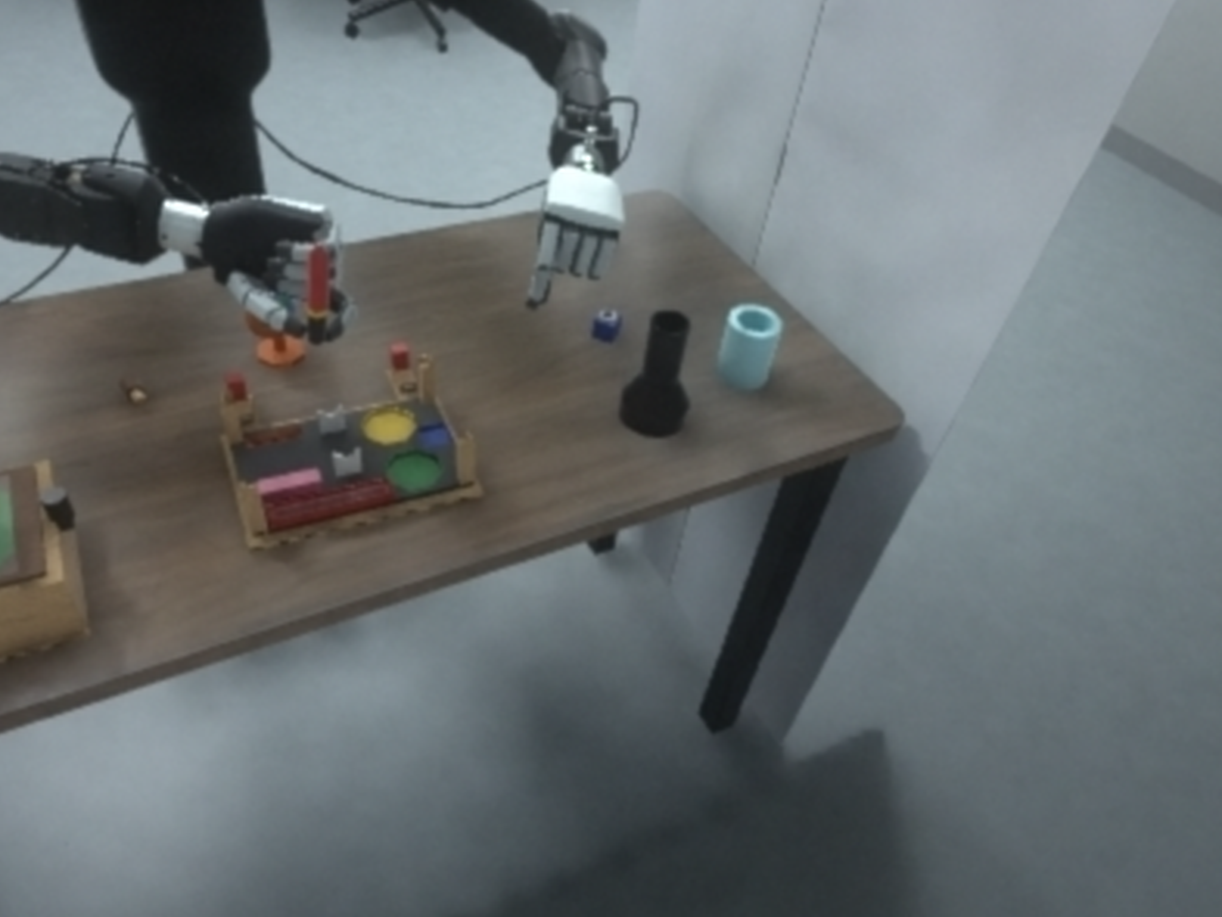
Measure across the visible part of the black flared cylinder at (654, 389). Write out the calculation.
Physical size ≈ 13.7 cm
Edge pixels: (654, 313), (654, 437)
Size in the image = 437 − 313 = 124 px
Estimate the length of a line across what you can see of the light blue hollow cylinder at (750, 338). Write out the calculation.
Physical size ≈ 9.9 cm
Edge pixels: (736, 388), (759, 308)
Size in the image = √((759 − 736)² + (388 − 308)²) = 83 px
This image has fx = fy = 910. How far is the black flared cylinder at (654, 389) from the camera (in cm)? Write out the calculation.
Distance from the camera = focal length × physical size ÷ size in the image = 910 × 13.7 ÷ 124 = 100.5 cm
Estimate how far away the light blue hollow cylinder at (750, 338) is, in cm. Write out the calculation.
Distance from the camera = focal length × physical size ÷ size in the image = 910 × 9.9 ÷ 83 = 108.5 cm
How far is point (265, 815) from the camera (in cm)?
146.5
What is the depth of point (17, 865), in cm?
138.0
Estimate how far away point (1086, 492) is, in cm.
217.0
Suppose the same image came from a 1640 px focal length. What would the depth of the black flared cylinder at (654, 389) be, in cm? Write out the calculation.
Distance from the camera = focal length × physical size ÷ size in the image = 1640 × 13.7 ÷ 124 = 181.2 cm
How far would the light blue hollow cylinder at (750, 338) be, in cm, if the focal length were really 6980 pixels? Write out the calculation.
Distance from the camera = focal length × physical size ÷ size in the image = 6980 × 9.9 ÷ 83 = 832.6 cm
